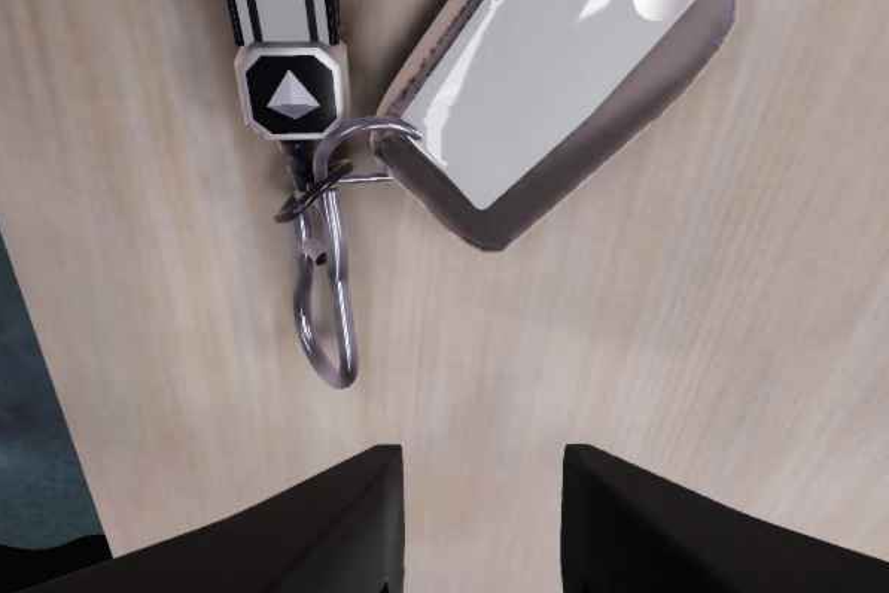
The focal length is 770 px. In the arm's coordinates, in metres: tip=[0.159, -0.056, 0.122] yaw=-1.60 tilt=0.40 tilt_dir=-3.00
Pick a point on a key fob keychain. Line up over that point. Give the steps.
Key fob keychain: pixel (504, 131)
Going straight down, the gripper lands at: (450, 168)
Error right in the image ~ 0.010 m
Error up in the image ~ 0.006 m
Image right, in the arm's axes = (cos(yaw), sin(yaw)) = (cos(-1.60), sin(-1.60)) = (-0.029, -1.000)
Image up, in the arm's axes = (-sin(yaw), cos(yaw)) = (1.000, -0.029)
Move = error right * image right + error up * image up = 0.010 * (-0.029, -1.000) + 0.006 * (1.000, -0.029) = (0.006, -0.010) m
Target = tip + move = (0.159, -0.056) + (0.006, -0.010) = (0.165, -0.066) m
Length of the move = sqrt(0.006**2 + (-0.010)**2) = 0.012 m
Already lined up (within 0.02 m)? 0.012 < 0.02, so yes
